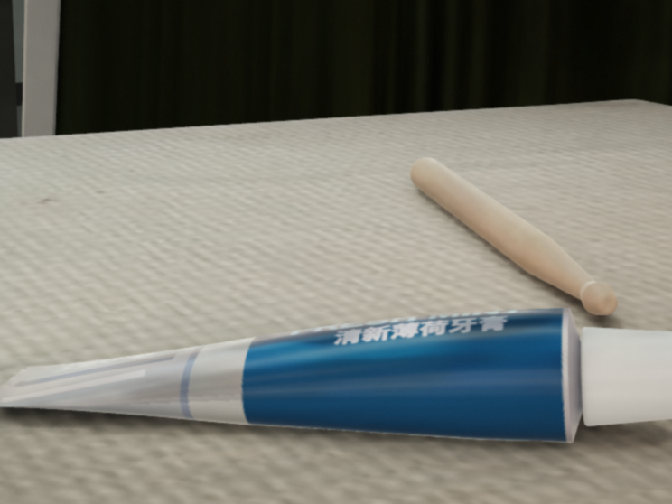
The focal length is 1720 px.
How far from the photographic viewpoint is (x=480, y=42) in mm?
1225

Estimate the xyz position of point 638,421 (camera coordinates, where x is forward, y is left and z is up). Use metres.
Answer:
(0.452, -0.079, -0.044)

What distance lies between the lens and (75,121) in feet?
4.629

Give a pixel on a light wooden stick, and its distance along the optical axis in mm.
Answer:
(496, 226), 660 mm

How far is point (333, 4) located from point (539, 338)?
0.855 m

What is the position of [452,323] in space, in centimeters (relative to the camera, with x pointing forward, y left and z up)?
(45.6, -3.1, -1.9)

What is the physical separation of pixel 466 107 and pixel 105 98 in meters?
0.323

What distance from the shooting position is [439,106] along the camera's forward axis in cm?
124.9

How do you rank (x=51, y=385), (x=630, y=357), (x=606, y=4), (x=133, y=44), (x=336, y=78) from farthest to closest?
(x=133, y=44) > (x=336, y=78) > (x=606, y=4) > (x=51, y=385) > (x=630, y=357)

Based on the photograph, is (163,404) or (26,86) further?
(26,86)

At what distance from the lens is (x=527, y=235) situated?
633 millimetres

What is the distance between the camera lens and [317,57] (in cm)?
129.2

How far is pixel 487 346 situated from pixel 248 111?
896mm

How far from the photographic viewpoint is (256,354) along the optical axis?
46.3 centimetres

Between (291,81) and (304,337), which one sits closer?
(304,337)

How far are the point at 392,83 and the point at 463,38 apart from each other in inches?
2.64

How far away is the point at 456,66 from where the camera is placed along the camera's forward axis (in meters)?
1.234

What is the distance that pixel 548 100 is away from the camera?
120.5 cm
